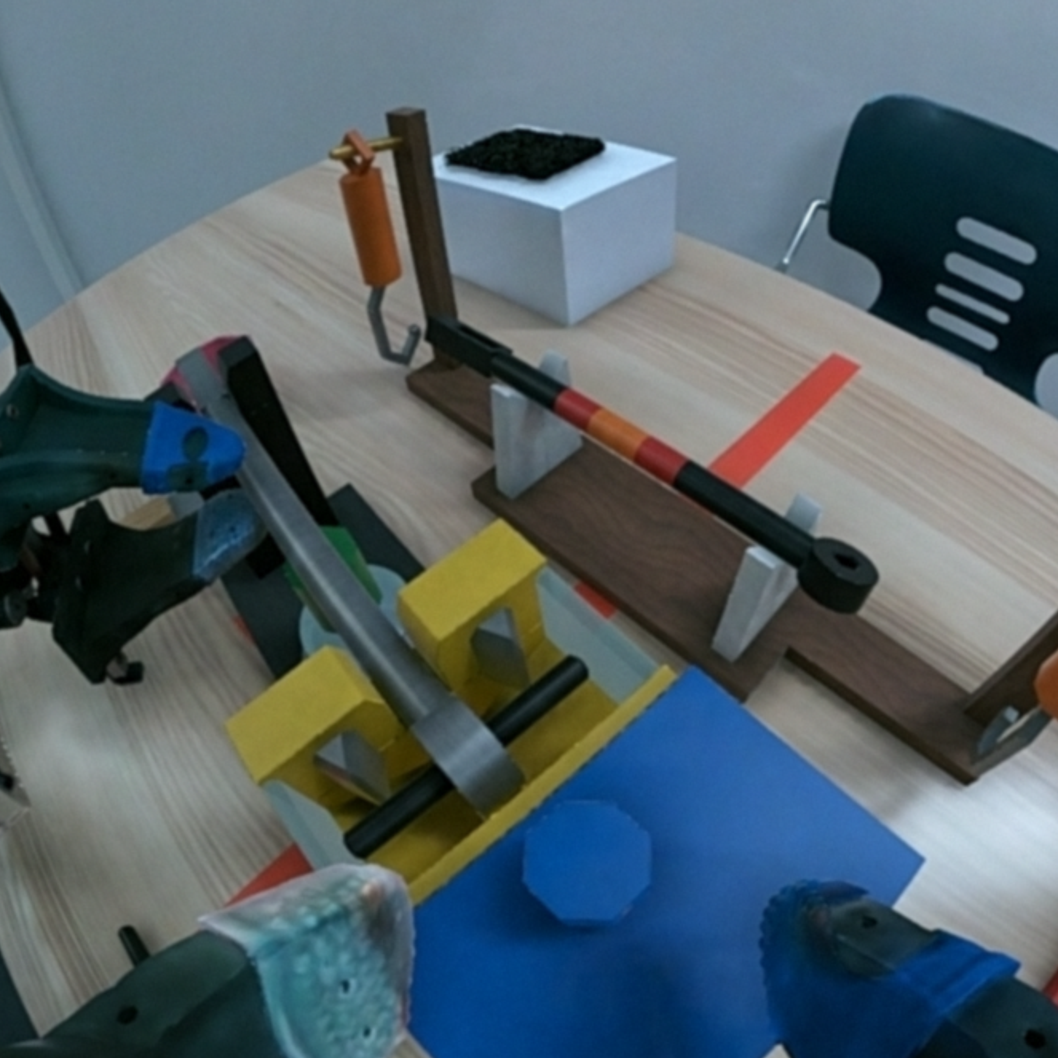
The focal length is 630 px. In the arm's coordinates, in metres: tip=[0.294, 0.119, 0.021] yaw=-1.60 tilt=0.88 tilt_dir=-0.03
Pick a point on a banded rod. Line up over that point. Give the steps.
Banded rod: at (824, 583)
Going straight down, the gripper lands at: (595, 887)
Gap right in the image ≈ 0.064 m
Gap up in the image ≈ 0.088 m
Image right, in the arm's axes = (cos(yaw), sin(yaw)) = (cos(-1.60), sin(-1.60)) = (-0.029, -1.000)
Image up, in the arm's axes = (-sin(yaw), cos(yaw)) = (1.000, -0.029)
Move = gap right × image right + gap up × image up = 0.064 × (-0.029, -1.000) + 0.088 × (1.000, -0.029) = (0.086, -0.067) m
New position = tip + move = (0.294, 0.119) + (0.086, -0.067) = (0.380, 0.052) m
Length of the move = √(0.086² + (-0.067)²) = 0.109 m
Already lined up (within 0.02 m)? 0.109 ≥ 0.02, so no
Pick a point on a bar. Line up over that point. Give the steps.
Bar: at (476, 771)
Going straight down, the gripper lands at: (595, 887)
Gap right in the image ≈ -0.024 m
Gap up in the image ≈ 0.022 m
Image right, in the arm's axes = (cos(yaw), sin(yaw)) = (cos(-1.60), sin(-1.60)) = (-0.029, -1.000)
Image up, in the arm's axes = (-sin(yaw), cos(yaw)) = (1.000, -0.029)
Move = gap right × image right + gap up × image up = -0.024 × (-0.029, -1.000) + 0.022 × (1.000, -0.029) = (0.023, 0.023) m
New position = tip + move = (0.294, 0.119) + (0.023, 0.023) = (0.317, 0.142) m
Length of the move = √(0.023² + 0.023²) = 0.033 m
Already lined up (within 0.02 m)? 0.033 ≥ 0.02, so no
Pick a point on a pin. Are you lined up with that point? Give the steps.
Pin: at (428, 789)
Going straight down, the gripper lands at: (595, 887)
Gap right in the image ≈ -0.035 m
Gap up in the image ≈ 0.020 m
Image right, in the arm's axes = (cos(yaw), sin(yaw)) = (cos(-1.60), sin(-1.60)) = (-0.029, -1.000)
Image up, in the arm's axes = (-sin(yaw), cos(yaw)) = (1.000, -0.029)
Move = gap right × image right + gap up × image up = -0.035 × (-0.029, -1.000) + 0.020 × (1.000, -0.029) = (0.021, 0.034) m
New position = tip + move = (0.294, 0.119) + (0.021, 0.034) = (0.315, 0.153) m
Length of the move = √(0.021² + 0.034²) = 0.040 m
Lined up (within 0.02 m)? 0.040 ≥ 0.02, so no
